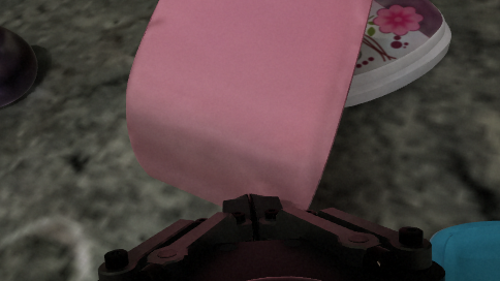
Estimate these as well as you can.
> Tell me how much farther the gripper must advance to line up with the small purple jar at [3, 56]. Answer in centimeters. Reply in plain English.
Along the gripper's pointing direction, the small purple jar at [3, 56] lies ahead of the fingertips by 23.4 cm.
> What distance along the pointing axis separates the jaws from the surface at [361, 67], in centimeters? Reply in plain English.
Only counting the approach direction, the surface at [361, 67] is forward of the fingertip plane by 16.6 cm.
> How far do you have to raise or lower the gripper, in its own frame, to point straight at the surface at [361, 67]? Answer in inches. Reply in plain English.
The up/down offset of the surface at [361, 67] from the tool axis, in the tool frame, is 2.6 in up.
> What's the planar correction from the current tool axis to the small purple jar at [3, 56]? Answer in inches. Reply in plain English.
Aligning the claw with the small purple jar at [3, 56] in the gripper's own frame takes 9.3 in left and 3.1 in up.
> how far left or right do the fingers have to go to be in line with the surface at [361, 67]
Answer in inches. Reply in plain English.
The side offset from the fingertips to the surface at [361, 67] works out to 4.2 in right.
